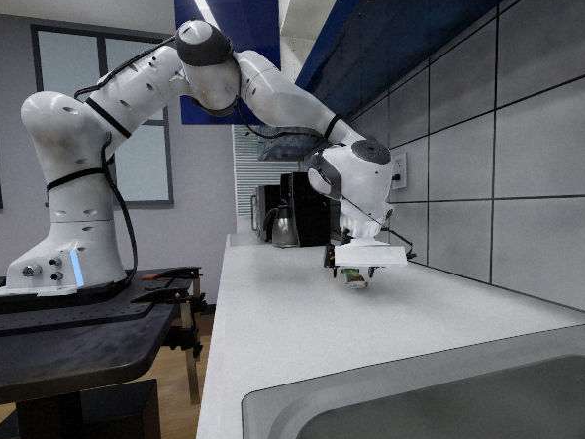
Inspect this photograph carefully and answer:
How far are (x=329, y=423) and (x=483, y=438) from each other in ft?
0.648

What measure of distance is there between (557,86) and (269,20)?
1.077m

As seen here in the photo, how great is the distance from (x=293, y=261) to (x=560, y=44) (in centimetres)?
82.8

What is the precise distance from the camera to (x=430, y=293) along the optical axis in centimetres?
55.9

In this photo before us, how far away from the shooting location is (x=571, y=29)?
1.473 ft

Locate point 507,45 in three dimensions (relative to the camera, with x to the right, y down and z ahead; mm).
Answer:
(459, -369, 553)

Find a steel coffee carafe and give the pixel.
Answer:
[285, 236]

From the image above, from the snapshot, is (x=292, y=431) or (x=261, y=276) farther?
(x=261, y=276)

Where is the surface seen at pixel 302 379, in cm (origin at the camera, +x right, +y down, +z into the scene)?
(1.2, 18.6, 29.5)

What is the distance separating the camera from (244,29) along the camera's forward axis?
1.131 m

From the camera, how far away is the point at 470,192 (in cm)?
64.4

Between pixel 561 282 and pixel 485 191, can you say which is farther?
pixel 485 191

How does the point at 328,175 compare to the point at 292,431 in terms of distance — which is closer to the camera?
the point at 292,431

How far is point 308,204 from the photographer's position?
125.8cm

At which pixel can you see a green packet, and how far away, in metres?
(353, 274), 0.655 metres

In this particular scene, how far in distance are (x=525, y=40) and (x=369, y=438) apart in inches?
29.41

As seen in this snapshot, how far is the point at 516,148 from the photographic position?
0.539 meters

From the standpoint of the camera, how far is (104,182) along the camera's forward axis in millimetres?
579

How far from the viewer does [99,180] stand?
56.6 centimetres
